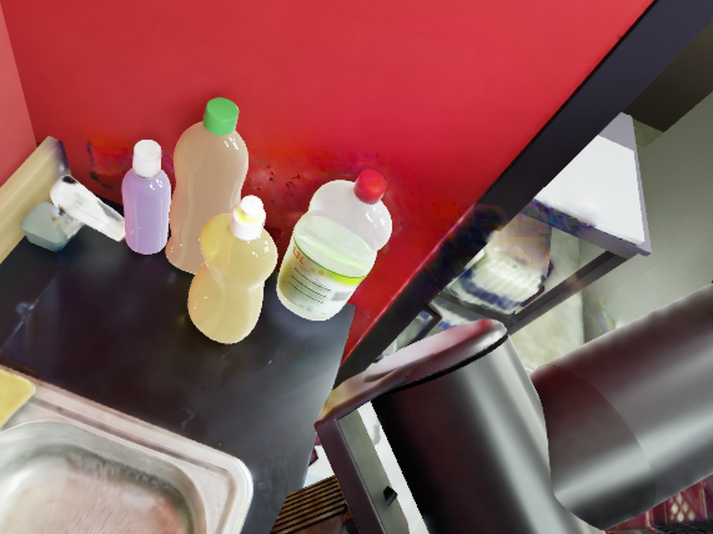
Operator: The purple bottle @ (x=149, y=215) or the yellow dish soap bottle @ (x=244, y=270), farther from camera? Return JSON.
Robot: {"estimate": "purple bottle"}
Operator: Need depth of point (x=496, y=520) from the camera. (Unit: centimeters) Return JSON.
Robot: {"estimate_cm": 21.8}
Operator: Looking at this photo, what's the depth of point (x=603, y=363)? (Unit: centimeters) Return JSON.
Robot: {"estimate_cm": 25.4}
Operator: Tell me: point (x=382, y=483) or point (x=525, y=253), which is nearer the camera? Return JSON.
Robot: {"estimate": "point (x=382, y=483)"}
